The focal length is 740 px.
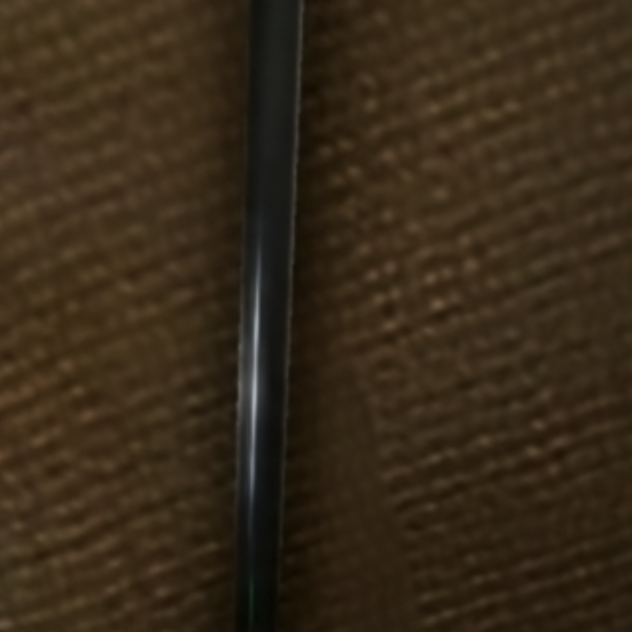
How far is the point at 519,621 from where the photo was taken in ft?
0.399

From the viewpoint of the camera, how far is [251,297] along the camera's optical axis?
0.088 meters

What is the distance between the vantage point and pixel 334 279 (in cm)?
9.8

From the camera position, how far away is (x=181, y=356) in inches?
3.82

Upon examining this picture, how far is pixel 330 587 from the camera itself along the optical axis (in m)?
0.112

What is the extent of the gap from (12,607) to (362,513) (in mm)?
52

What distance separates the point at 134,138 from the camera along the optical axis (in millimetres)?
89

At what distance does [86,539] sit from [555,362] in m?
0.068

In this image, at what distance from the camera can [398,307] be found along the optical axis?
3.97 inches

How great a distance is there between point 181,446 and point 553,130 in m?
0.062

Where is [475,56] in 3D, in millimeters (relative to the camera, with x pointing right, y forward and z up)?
(18, 93, 32)

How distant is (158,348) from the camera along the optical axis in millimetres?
96

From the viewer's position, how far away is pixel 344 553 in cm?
11.1

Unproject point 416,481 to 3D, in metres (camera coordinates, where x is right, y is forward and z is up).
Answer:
(0.012, 0.109, -0.022)

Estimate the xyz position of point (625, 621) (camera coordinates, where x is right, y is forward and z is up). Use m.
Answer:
(0.042, 0.125, -0.043)
